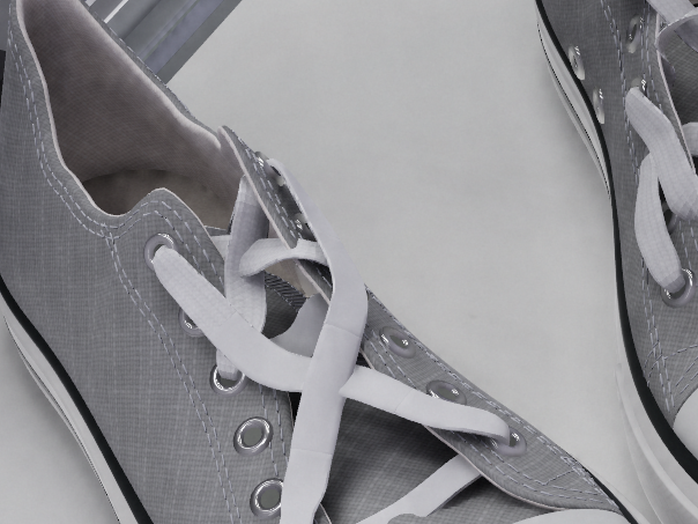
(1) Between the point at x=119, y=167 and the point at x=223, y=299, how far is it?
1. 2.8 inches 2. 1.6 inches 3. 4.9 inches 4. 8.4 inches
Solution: 3. 4.9 inches
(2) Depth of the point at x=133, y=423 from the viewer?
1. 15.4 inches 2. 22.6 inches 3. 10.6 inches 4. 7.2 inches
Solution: 2. 22.6 inches
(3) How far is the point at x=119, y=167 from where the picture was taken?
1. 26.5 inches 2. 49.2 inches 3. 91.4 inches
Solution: 1. 26.5 inches
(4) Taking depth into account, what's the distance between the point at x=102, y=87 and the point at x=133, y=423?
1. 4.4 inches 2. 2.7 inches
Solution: 1. 4.4 inches
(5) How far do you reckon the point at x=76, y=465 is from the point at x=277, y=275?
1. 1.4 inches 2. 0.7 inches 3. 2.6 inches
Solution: 3. 2.6 inches
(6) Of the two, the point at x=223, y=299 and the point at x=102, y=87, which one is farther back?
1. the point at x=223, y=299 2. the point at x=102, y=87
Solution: 2. the point at x=102, y=87
